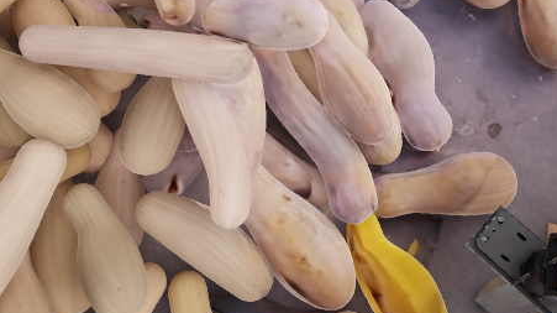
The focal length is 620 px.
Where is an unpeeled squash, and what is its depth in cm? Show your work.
Pixel: (294, 249)
Edges: (270, 266), (322, 214)
Apparent size = sqrt((322 - 270)^2 + (266 - 214)^2) = 74 px
True size ≈ 13.1 cm
Distance = focal length * true size / apparent size = 620 * 13.1 / 74 = 109.8 cm
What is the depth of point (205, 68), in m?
0.97
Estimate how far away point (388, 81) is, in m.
1.25
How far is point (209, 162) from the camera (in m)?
1.01
